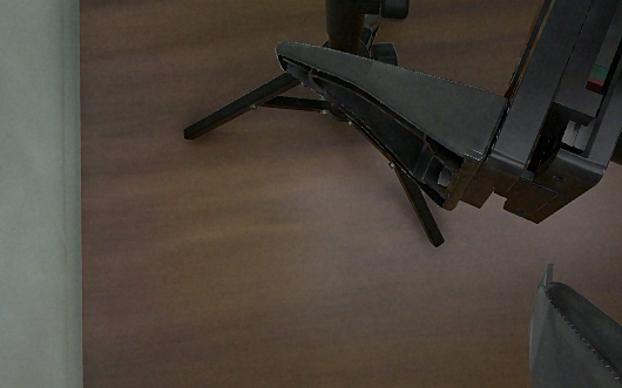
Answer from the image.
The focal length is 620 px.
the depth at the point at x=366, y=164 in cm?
36.6 cm
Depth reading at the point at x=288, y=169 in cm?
36.7 cm
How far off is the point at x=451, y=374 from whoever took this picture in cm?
34.1 cm
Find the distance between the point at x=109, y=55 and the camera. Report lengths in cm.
38.6 cm
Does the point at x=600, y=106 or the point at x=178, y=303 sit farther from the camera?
The point at x=178, y=303
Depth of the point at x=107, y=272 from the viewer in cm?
36.0 cm
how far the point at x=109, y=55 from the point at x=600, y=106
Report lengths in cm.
30.9 cm
